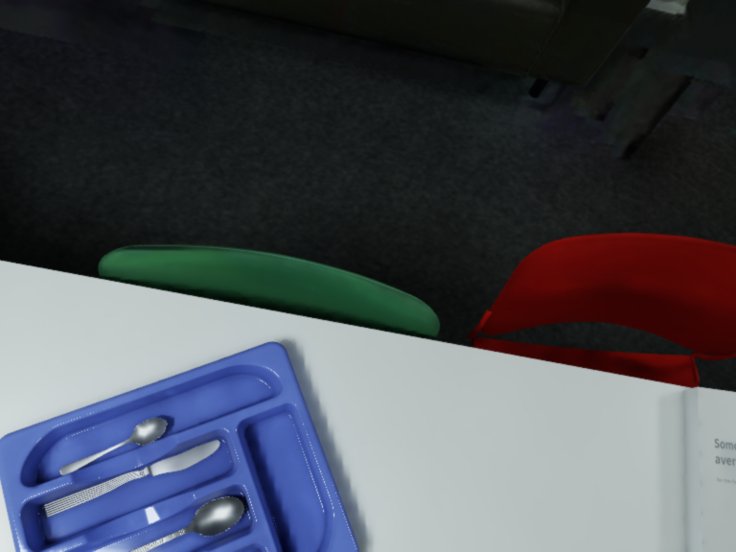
Please report the distance between the lens and the steel teaspoon at [146, 432].
Options: 0.77 m | 0.19 m | 0.38 m | 1.56 m

0.77 m

Which is the far one, the red chair at [722, 286] or the ribbed knife at [189, 458]?
Options: the red chair | the ribbed knife

the red chair

Work out how far the spoon at [226, 510] is from the camera's viewpoint.
Options: 0.36 m | 0.75 m

0.75 m

The ribbed knife at [189, 458] and the spoon at [226, 510]: distance?
Options: 0.03 m | 0.05 m | 0.08 m | 0.02 m

0.08 m

